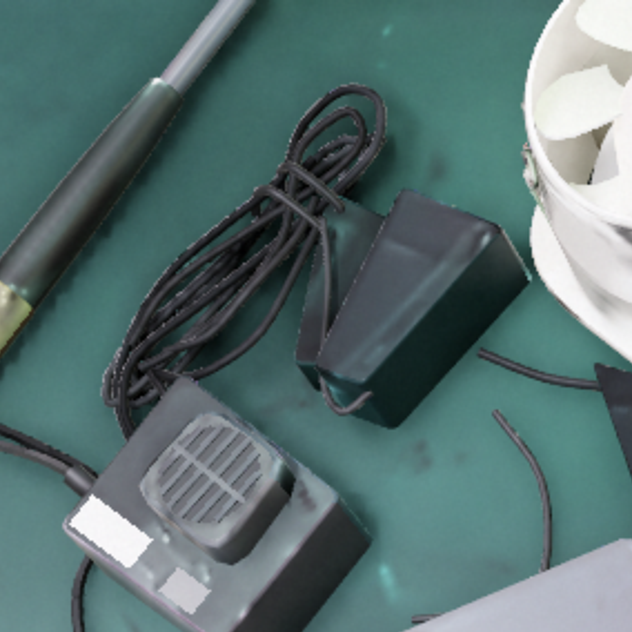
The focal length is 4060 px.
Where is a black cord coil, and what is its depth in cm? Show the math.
Position in the image: (141, 343)
Opposite edges: (115, 413), (387, 110)
Apparent size = √((387 - 115)² + (413 - 110)²) = 407 px
Real size ≈ 14.7 cm
Depth = focal length · real size / apparent size = 4060 · 14.7 / 407 = 146.6 cm
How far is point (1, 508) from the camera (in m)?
1.488
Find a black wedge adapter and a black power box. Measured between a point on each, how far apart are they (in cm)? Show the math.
Black wedge adapter: pixel (443, 281), depth ≈ 141.9 cm
Black power box: pixel (245, 588), depth ≈ 139.5 cm
Offset across the image ≈ 12.7 cm
Depth offset = 141.9 - 139.5 = 2.4 cm
Straight-line distance = √(offset across the image² + depth offset²) = √(12.7² + 2.4²) = 12.9 cm
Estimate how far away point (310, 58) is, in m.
1.522
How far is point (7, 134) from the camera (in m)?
1.554
